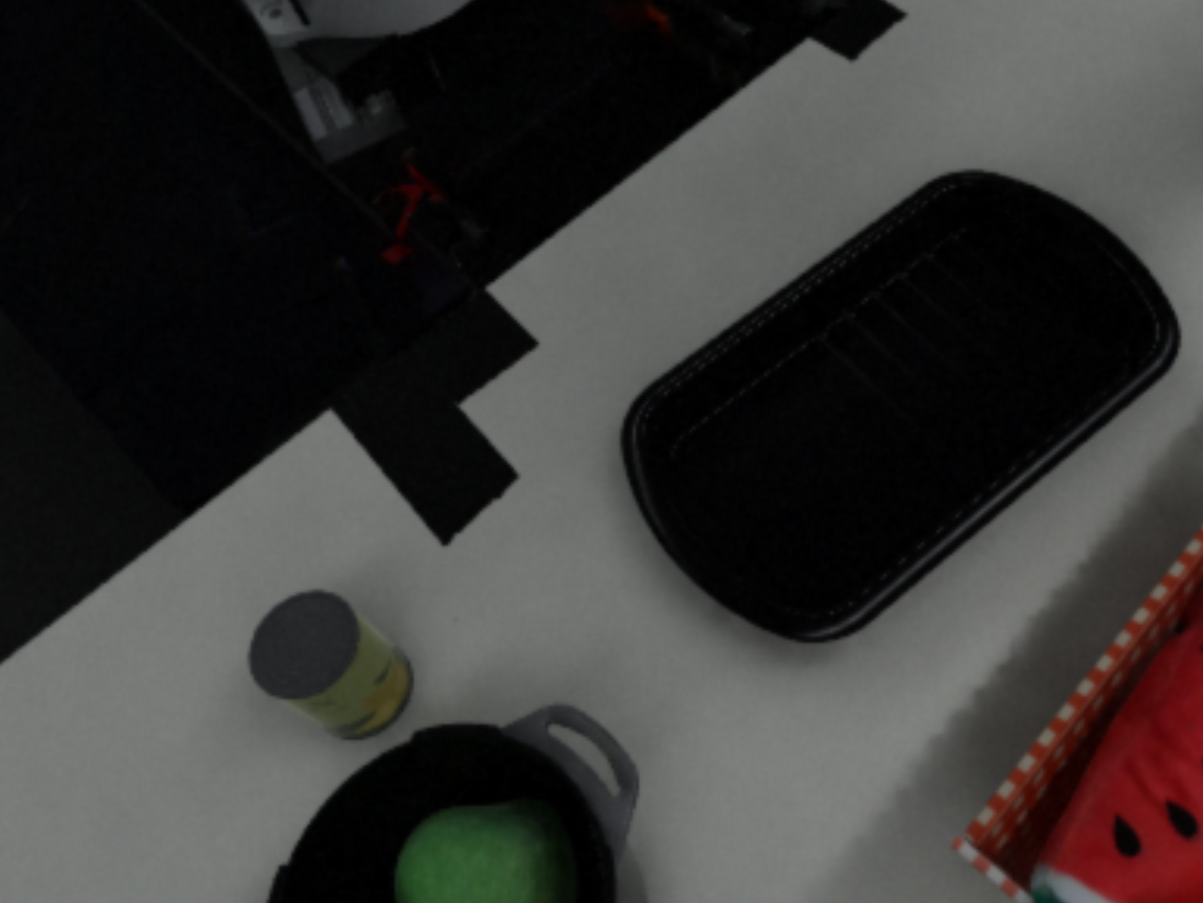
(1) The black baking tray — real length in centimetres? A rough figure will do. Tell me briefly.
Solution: Approximately 26 cm.
